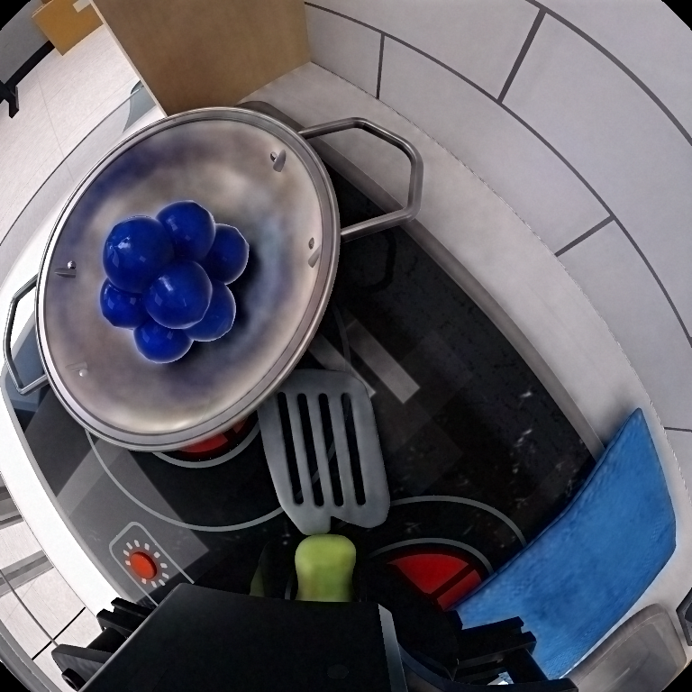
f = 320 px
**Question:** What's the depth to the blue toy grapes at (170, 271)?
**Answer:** Measured from the camera, the blue toy grapes at (170, 271) is 0.066 meters away.

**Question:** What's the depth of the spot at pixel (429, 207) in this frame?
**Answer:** The estimated depth of the spot at pixel (429, 207) from the camera is 0.104 meters.

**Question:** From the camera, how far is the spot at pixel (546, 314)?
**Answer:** The estimated depth of the spot at pixel (546, 314) from the camera is 0.100 meters.

